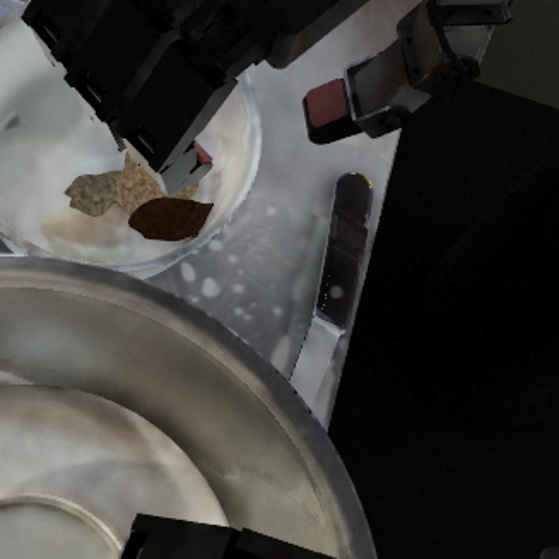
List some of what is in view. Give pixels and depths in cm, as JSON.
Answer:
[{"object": "black-handled knife", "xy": [349, 221], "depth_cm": 76.7}]

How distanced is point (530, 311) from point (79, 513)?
51.2cm

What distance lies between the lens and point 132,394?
2.297ft

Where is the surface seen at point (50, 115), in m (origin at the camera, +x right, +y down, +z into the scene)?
(-0.138, -0.099, 0.765)

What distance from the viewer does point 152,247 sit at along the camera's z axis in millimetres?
754

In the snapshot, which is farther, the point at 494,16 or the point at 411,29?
the point at 411,29

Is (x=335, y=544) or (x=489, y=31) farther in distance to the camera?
(x=335, y=544)

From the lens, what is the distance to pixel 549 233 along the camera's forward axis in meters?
0.965

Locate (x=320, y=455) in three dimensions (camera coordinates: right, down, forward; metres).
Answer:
(0.020, 0.086, 0.638)

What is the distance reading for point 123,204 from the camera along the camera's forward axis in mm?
757

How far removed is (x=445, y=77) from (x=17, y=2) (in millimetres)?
312

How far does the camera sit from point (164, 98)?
0.550m

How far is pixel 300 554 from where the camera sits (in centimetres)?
36.6

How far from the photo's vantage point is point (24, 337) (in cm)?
67.7

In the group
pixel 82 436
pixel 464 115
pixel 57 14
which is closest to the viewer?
pixel 57 14

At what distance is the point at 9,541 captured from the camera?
638mm

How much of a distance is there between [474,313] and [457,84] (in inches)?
21.61

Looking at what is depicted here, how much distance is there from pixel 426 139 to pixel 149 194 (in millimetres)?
651
